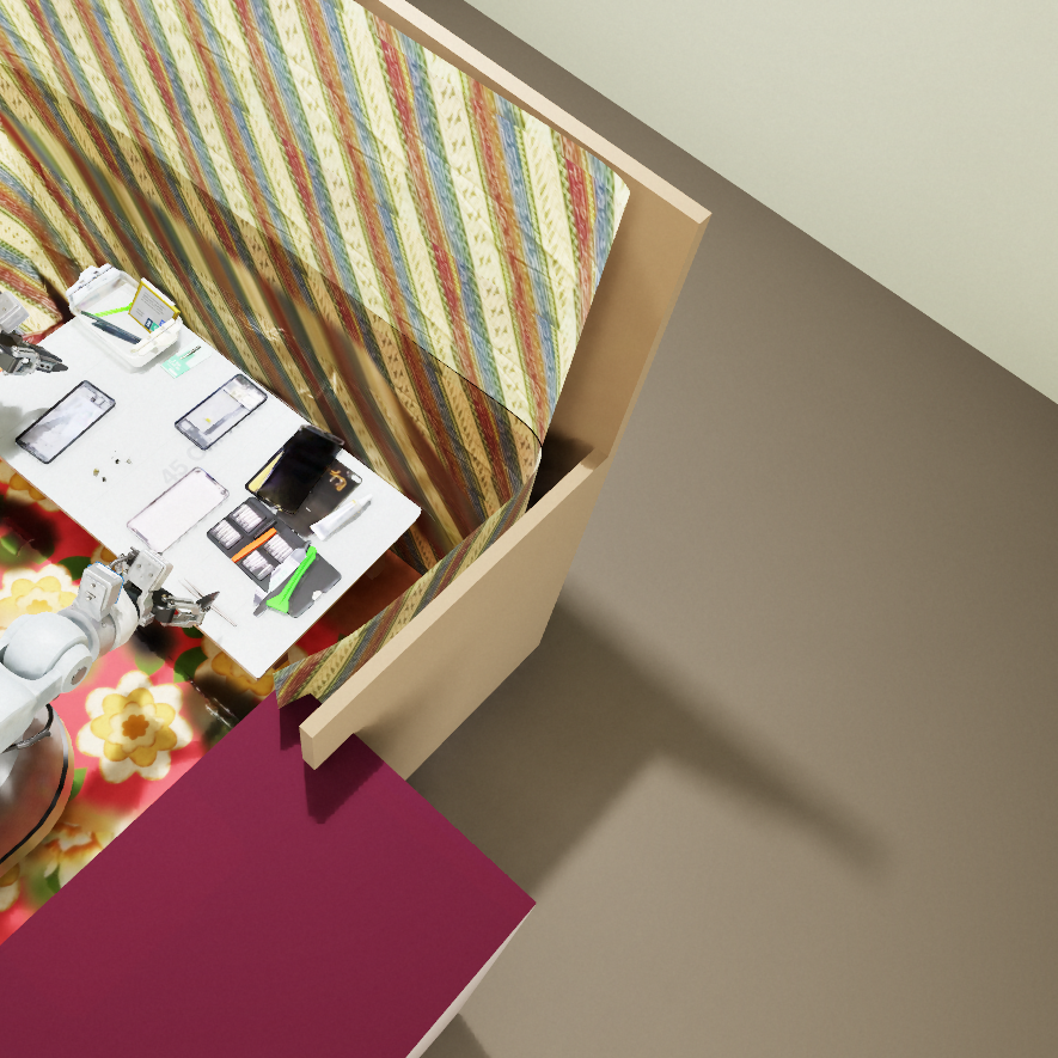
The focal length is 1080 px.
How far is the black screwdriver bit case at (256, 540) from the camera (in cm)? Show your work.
Real span ≈ 10.2 cm
Edges: (235, 564), (278, 518)
Span in the image = √((278 - 235)² + (564 - 518)²) = 63 px
Distance from the camera = focal length · real span / span in the image = 1080 · 10.2 / 63 = 174.9 cm
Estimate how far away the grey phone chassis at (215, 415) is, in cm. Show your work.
Real span ≈ 14.7 cm
Edges: (187, 438), (254, 384)
Span in the image = √((254 - 187)² + (438 - 384)²) = 86 px
Distance from the camera = focal length · real span / span in the image = 1080 · 14.7 / 86 = 184.6 cm
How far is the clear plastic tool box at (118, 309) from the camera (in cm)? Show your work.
Real span ≈ 18.7 cm
Edges: (79, 277), (165, 348)
Span in the image = √((165 - 79)² + (348 - 277)²) = 112 px
Distance from the camera = focal length · real span / span in the image = 1080 · 18.7 / 112 = 180.3 cm
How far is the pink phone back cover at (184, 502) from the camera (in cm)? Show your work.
Real span ≈ 15.4 cm
Edges: (141, 540), (213, 478)
Span in the image = √((213 - 141)² + (540 - 478)²) = 95 px
Distance from the camera = focal length · real span / span in the image = 1080 · 15.4 / 95 = 175.1 cm
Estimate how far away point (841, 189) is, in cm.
229.2
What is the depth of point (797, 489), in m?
2.121
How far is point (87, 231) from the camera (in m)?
1.821
